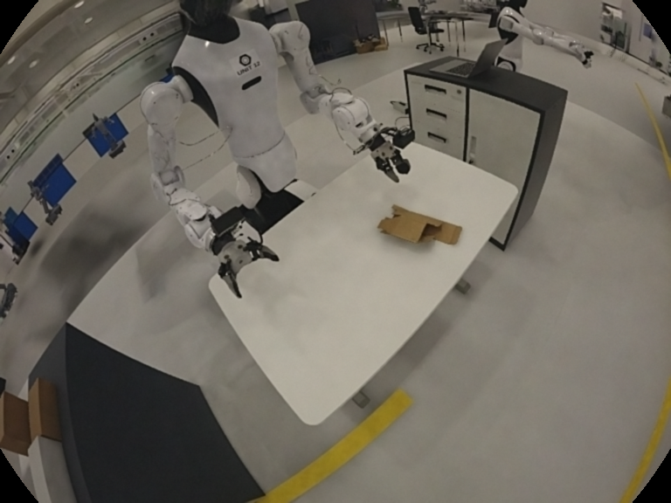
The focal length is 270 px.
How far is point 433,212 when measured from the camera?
81.2 cm

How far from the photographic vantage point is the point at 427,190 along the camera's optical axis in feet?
2.874

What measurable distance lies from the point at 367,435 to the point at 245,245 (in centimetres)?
99.9

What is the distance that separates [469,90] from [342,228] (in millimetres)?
852

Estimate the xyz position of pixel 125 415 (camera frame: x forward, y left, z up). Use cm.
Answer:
(61.5, 74.6, -58.1)

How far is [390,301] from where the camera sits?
0.669m

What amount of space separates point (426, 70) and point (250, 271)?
1.254 m

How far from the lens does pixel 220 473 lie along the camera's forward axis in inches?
31.21

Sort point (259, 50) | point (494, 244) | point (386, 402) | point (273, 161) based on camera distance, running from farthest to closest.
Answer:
point (494, 244), point (386, 402), point (273, 161), point (259, 50)

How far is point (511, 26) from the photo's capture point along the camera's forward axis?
124.3 centimetres

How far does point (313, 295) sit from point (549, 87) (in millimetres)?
1407

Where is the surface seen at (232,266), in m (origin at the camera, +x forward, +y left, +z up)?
(0.557, 0.225, -0.033)

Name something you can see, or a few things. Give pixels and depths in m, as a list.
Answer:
- brown cardboard carton (446, 233): 0.751 m
- laptop (492, 50): 0.818 m

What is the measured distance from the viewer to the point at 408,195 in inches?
34.74

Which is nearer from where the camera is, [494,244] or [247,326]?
[247,326]

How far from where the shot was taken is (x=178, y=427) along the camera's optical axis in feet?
2.754

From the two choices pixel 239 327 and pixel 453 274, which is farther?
pixel 239 327

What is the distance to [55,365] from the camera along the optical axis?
19.93 inches
